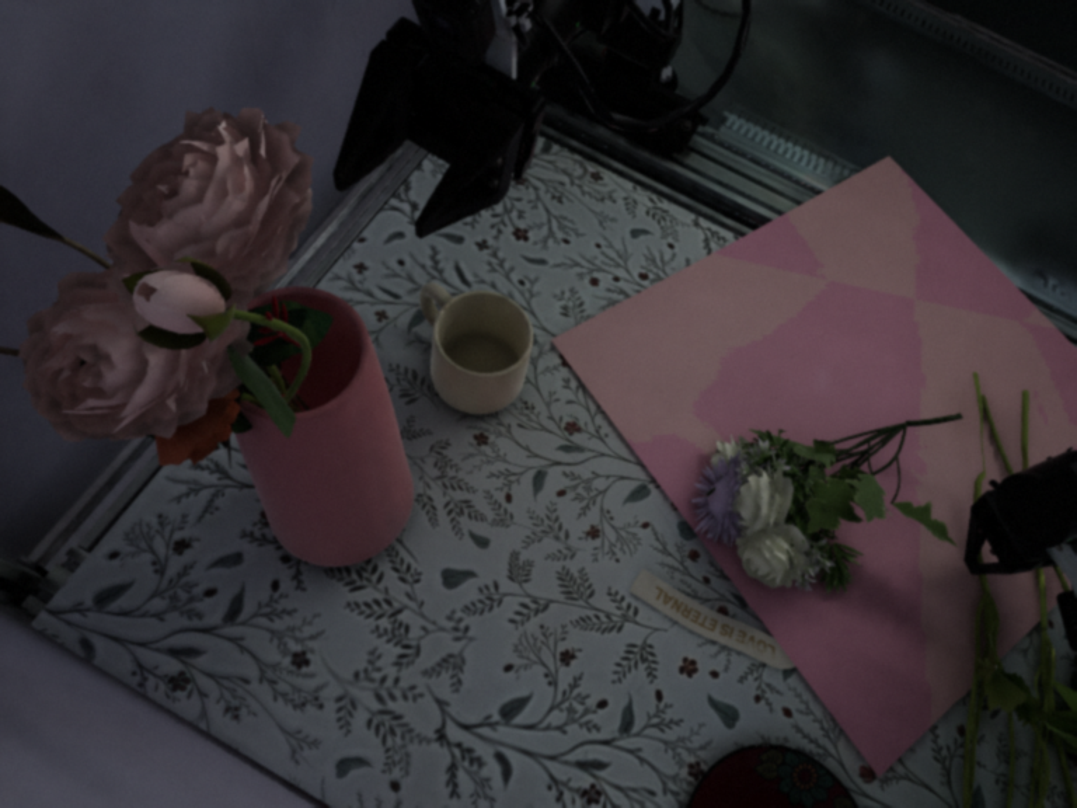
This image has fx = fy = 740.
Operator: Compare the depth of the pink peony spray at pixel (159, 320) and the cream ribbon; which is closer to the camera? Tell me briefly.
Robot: The pink peony spray sits closer.
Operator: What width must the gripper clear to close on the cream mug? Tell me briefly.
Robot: Looks like 8.6 cm.
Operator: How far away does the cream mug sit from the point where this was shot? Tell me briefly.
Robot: 75.3 cm from the camera.
